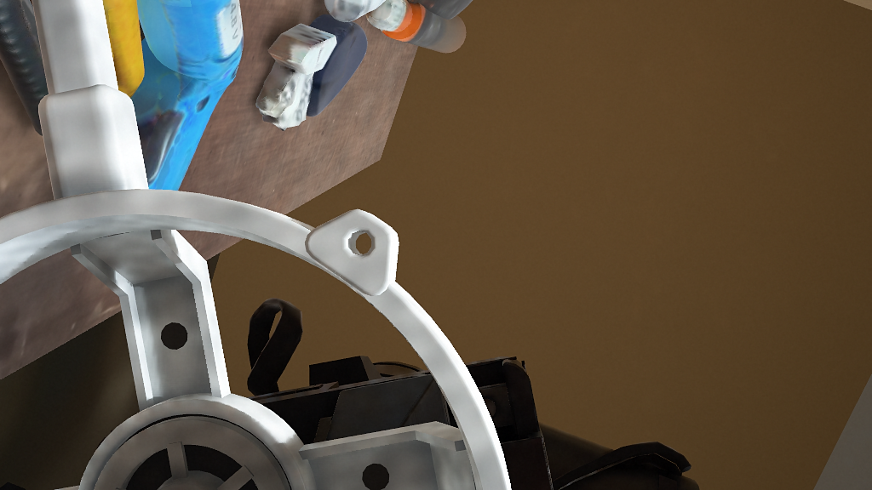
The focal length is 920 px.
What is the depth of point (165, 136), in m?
0.49
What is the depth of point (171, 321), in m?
0.13
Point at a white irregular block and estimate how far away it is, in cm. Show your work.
Location: (289, 76)
Edge pixels: (270, 123), (310, 27)
Span in pixels = sqrt((310 - 270)^2 + (123 - 27)^2) = 104 px
Actual span ≈ 8.8 cm
Distance from the camera = focal length * actual span / span in pixels = 920 * 8.8 / 104 = 77.8 cm
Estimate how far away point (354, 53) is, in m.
0.90
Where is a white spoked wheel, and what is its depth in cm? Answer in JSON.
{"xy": [197, 395], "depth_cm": 13.1}
